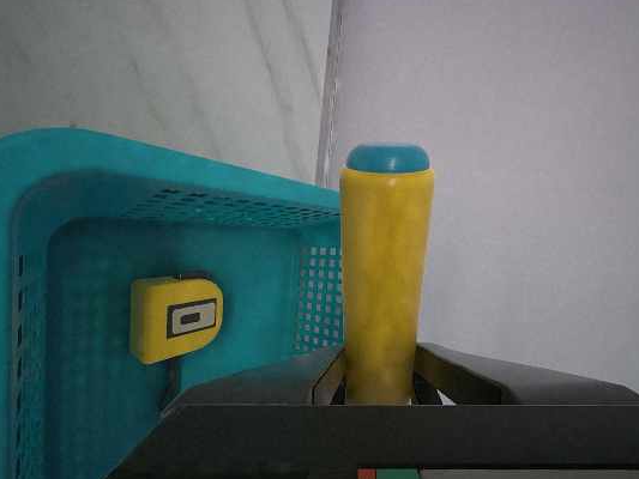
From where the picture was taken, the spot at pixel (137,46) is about 8.4 inches away.
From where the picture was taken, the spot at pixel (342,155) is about 15.0 inches away.
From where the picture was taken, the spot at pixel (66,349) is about 7.9 inches away.
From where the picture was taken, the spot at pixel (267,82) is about 11.4 inches away.
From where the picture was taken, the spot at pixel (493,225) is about 9.9 inches away.
